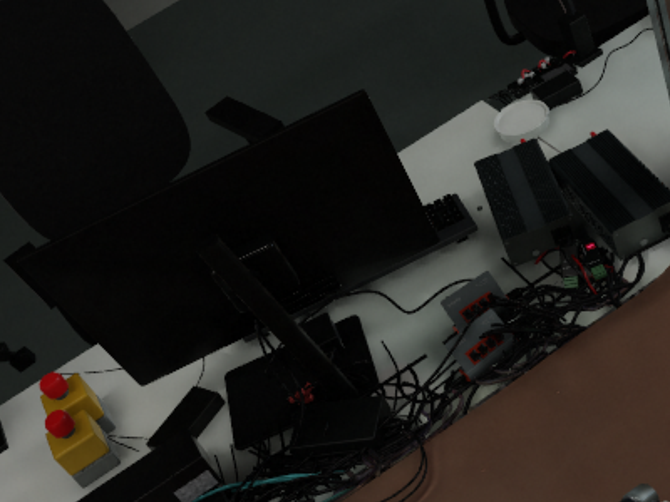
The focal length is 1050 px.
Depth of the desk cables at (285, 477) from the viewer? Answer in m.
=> 1.51
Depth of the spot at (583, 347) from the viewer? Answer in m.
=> 1.48
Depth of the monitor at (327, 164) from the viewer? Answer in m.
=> 1.48
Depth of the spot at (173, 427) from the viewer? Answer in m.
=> 1.70
